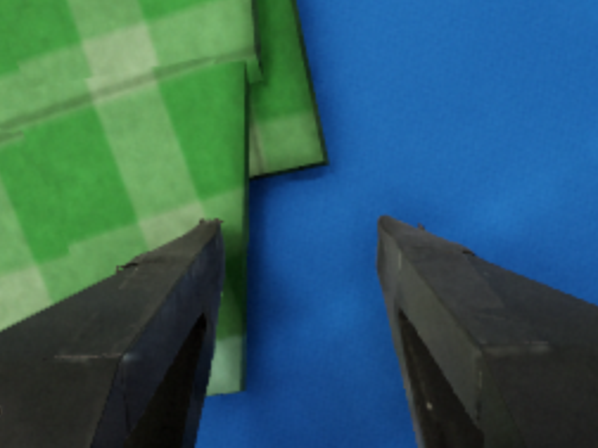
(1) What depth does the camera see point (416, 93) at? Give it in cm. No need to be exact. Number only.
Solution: 17
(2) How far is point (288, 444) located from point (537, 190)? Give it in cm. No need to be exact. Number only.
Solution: 8
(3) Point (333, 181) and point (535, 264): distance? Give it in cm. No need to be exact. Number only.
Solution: 5
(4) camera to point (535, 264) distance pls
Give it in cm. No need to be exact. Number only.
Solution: 17
